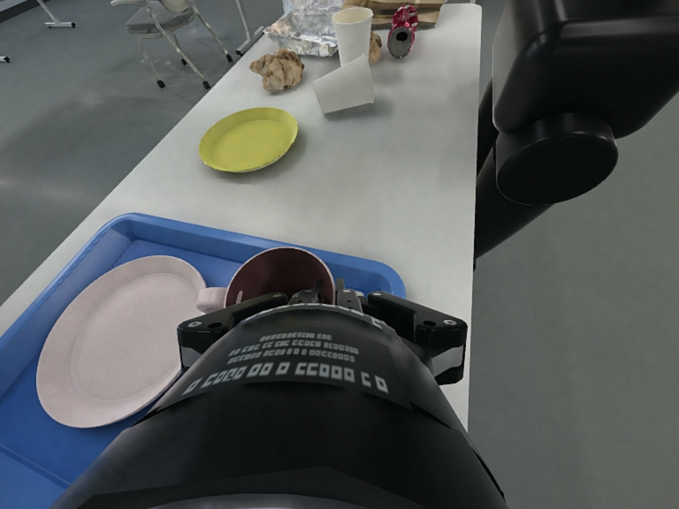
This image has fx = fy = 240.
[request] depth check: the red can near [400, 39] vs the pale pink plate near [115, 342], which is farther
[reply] red can
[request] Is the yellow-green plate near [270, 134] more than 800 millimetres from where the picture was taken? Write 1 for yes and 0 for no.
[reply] 0
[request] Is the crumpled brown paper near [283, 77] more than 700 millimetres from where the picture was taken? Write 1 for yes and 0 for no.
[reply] 0
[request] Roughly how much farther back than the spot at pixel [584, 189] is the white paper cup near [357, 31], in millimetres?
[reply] 132
